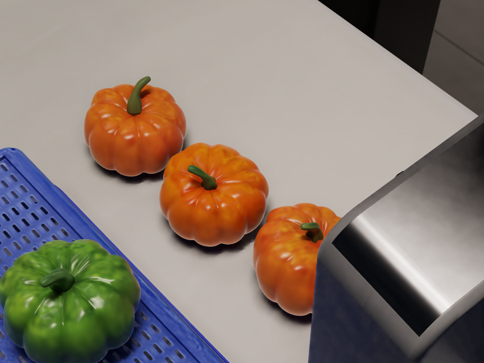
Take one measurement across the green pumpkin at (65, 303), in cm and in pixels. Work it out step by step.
Real size ≈ 8.1 cm
Opposite edges: (1, 305), (139, 301)
Size in pixels = sqrt((139 - 1)^2 + (305 - 301)^2) = 138 px
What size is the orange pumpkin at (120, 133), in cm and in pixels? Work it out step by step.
Real size ≈ 8.3 cm
Opposite edges: (86, 143), (184, 115)
Size in pixels = sqrt((184 - 86)^2 + (143 - 115)^2) = 102 px
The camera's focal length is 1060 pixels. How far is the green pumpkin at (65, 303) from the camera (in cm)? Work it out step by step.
Distance from the camera = focal length * real size / size in pixels = 1060 * 8.1 / 138 = 62.2 cm
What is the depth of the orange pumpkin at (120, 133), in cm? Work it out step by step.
Distance from the camera = focal length * real size / size in pixels = 1060 * 8.3 / 102 = 86.3 cm
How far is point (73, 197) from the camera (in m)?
0.850
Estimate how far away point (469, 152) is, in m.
0.282
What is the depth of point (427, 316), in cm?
26.1
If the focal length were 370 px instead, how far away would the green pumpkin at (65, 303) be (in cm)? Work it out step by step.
Distance from the camera = focal length * real size / size in pixels = 370 * 8.1 / 138 = 21.7 cm
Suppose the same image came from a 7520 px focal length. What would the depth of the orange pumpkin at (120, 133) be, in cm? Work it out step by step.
Distance from the camera = focal length * real size / size in pixels = 7520 * 8.3 / 102 = 611.9 cm
